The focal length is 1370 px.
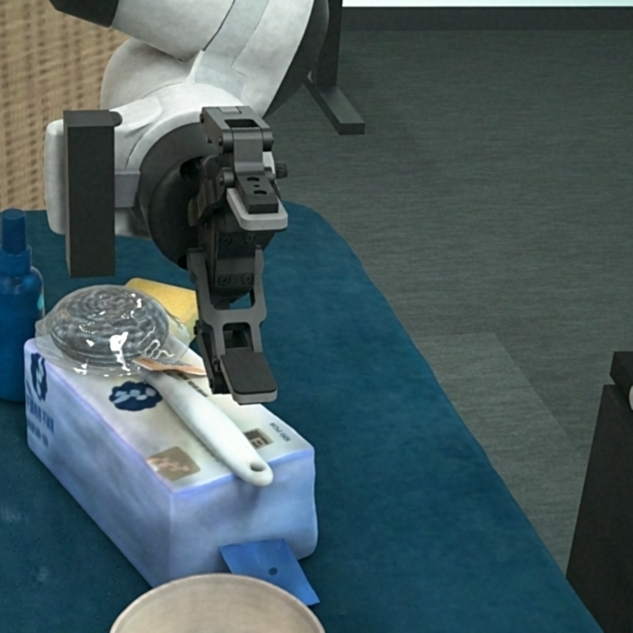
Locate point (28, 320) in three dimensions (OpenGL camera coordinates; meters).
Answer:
(-0.209, -0.003, -0.987)

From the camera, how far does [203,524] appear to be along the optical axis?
80.7 centimetres

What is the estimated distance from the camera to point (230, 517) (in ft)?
2.684

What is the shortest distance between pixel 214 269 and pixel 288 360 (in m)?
0.407

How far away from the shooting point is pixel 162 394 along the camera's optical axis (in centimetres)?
86.2

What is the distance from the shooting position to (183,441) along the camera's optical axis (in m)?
0.832

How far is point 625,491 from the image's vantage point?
41.87 inches

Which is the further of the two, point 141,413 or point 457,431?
point 457,431

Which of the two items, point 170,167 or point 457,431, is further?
point 457,431

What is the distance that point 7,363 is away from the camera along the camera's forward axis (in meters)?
1.006

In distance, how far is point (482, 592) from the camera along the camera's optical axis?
867 millimetres

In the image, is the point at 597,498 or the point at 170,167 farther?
the point at 597,498

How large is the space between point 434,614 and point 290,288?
43.5 cm

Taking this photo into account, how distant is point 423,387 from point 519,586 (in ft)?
0.796

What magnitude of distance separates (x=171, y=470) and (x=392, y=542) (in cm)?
17.7

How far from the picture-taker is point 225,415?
33.00 inches

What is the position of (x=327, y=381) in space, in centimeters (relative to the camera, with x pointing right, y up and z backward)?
(0.9, -5.2, -107.9)
